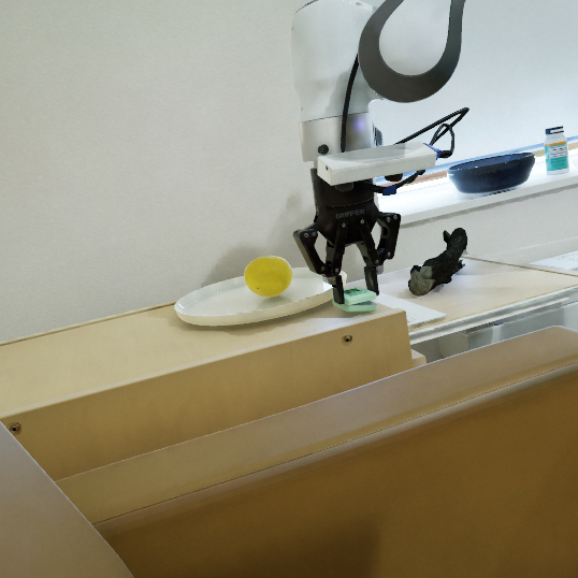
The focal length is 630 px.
- If I drew a straight line from the black sock near (x=432, y=266) to the mint-green rounded block near (x=357, y=297), how long would it be? (Unit: inches) Round it.
- Somewhere around 8in.
- what depth is the blue bowl near (x=464, y=178) at
(Unit: inches) Round it.
- 53in or so.
- Using depth, how far is point (x=147, y=271) from point (x=118, y=222)? (Unit: inches) Round it.
- That's roughly 4in.
- Checking: how far is point (x=243, y=436) from my camera right now? (Unit: inches) Round it.
- Maybe 24in.
